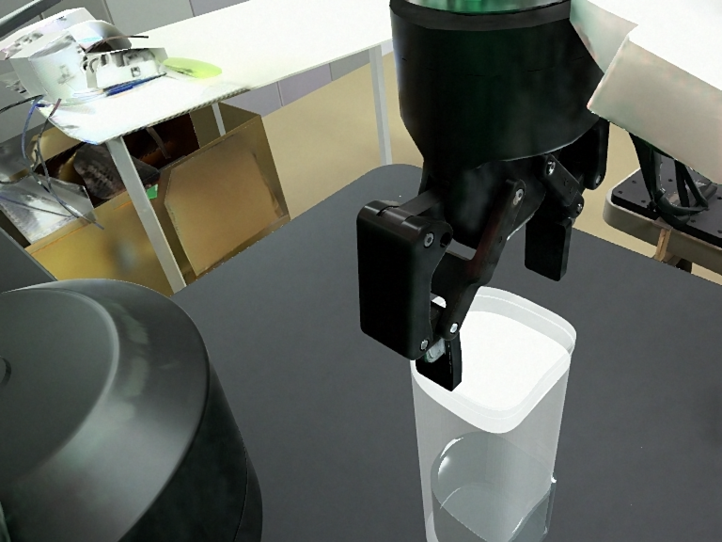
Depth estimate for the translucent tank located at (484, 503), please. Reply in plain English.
Looking through the camera, the translucent tank located at (484, 503) is about 34.7 cm away.

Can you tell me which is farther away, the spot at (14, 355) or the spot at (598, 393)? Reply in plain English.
Comparing the spot at (14, 355) with the spot at (598, 393), the object at greater depth is the spot at (598, 393).

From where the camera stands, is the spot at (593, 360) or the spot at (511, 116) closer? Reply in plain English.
Checking the spot at (593, 360) against the spot at (511, 116), the one with less depth is the spot at (511, 116).

